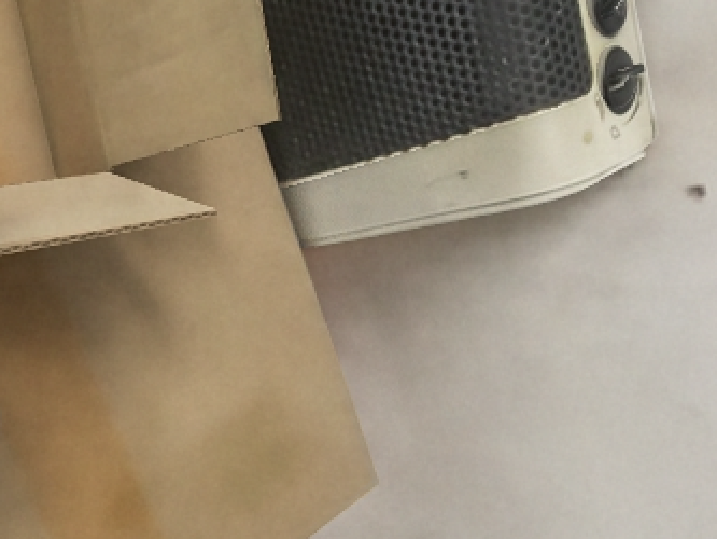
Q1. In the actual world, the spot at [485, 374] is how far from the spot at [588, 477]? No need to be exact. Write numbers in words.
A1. eleven centimetres

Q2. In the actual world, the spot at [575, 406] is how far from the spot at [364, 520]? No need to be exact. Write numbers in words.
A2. thirty-seven centimetres

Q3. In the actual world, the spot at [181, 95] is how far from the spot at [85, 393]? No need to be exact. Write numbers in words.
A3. nineteen centimetres

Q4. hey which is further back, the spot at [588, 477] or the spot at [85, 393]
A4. the spot at [588, 477]

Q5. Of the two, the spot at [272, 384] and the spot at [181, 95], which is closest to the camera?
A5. the spot at [181, 95]

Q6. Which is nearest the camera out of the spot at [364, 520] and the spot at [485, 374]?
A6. the spot at [485, 374]

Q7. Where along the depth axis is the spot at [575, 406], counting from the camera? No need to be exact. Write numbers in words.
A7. fifty-six centimetres

